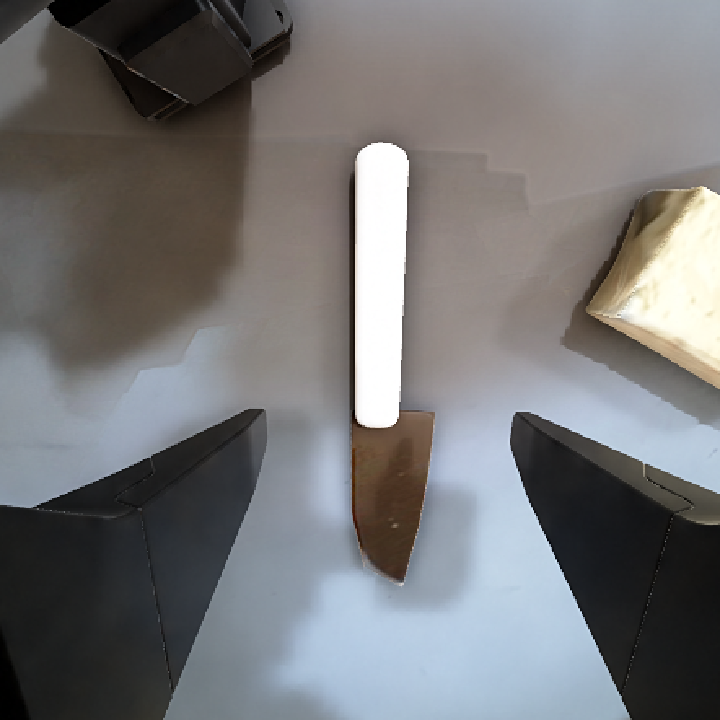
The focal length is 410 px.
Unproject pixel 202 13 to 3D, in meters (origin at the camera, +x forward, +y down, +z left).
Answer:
(0.101, -0.089, 0.040)

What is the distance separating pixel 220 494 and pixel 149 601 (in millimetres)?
22

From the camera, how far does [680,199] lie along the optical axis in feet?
0.46

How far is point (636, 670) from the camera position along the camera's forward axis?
0.07 meters

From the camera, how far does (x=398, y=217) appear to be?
151 millimetres

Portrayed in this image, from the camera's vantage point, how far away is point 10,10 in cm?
6.0

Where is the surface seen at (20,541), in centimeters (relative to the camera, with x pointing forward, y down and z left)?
(4.2, 1.8, 3.3)

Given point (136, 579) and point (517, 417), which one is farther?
point (517, 417)

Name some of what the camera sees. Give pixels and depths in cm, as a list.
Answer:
- cheese block (715, 328): 14.5 cm
- kitchen knife (404, 452): 19.7 cm

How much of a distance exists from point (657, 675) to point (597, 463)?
31mm

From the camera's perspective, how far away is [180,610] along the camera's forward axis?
7.3cm

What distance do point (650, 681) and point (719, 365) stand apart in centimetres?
13.5

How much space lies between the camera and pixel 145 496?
63 mm

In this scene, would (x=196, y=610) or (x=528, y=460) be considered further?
(x=528, y=460)

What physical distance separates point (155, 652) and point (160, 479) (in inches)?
1.01

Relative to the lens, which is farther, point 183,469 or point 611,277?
point 611,277

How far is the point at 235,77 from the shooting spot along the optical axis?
0.451ft

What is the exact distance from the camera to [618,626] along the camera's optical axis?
0.07 metres
